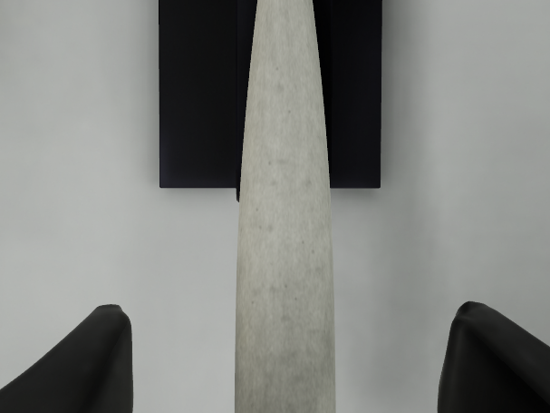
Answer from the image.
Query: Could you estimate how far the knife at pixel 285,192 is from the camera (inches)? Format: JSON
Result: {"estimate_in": 5.4}
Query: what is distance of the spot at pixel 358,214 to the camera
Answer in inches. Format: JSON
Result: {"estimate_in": 11.2}
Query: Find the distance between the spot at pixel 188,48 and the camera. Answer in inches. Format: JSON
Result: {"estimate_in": 10.8}
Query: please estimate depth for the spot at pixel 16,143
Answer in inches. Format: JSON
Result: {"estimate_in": 11.0}
